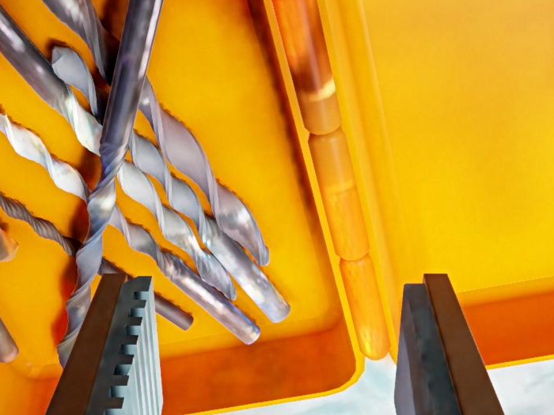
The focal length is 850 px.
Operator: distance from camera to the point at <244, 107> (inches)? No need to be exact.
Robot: Around 8 in.
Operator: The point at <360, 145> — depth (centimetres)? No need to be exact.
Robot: Close to 18 cm.
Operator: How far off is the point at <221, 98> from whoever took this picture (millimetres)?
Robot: Its depth is about 191 mm.
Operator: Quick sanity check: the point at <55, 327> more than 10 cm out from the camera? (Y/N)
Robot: Y
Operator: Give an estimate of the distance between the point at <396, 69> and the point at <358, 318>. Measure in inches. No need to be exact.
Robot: Approximately 2 in.
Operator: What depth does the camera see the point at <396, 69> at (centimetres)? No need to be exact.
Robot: It's about 19 cm away.
